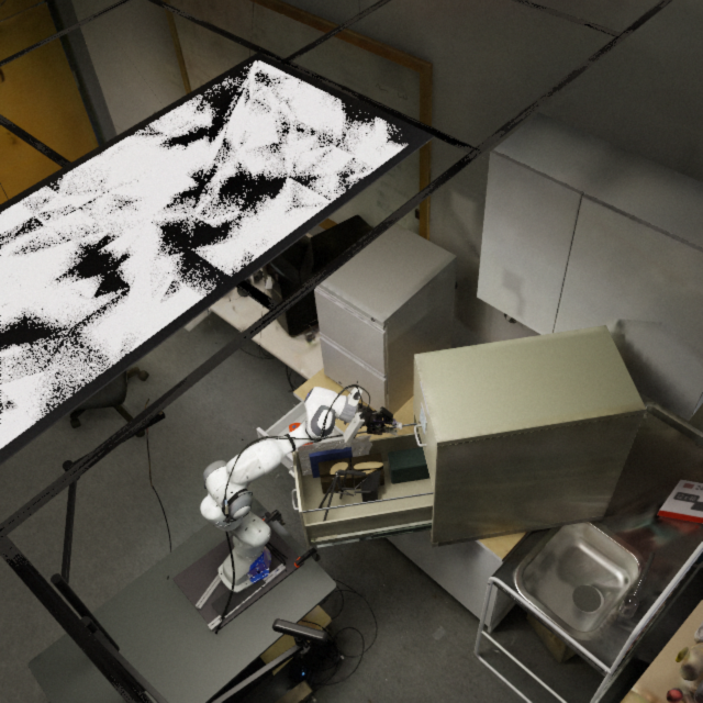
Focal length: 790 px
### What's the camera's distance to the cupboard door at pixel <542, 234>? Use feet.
Roughly 9.5 ft.

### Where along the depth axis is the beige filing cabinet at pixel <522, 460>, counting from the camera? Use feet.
Close to 9.0 ft.

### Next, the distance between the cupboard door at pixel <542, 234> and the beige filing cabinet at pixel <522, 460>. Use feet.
Roughly 2.7 ft in a straight line.

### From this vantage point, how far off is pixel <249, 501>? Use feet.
It's roughly 8.8 ft from the lens.

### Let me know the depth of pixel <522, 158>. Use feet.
9.1 ft from the camera.

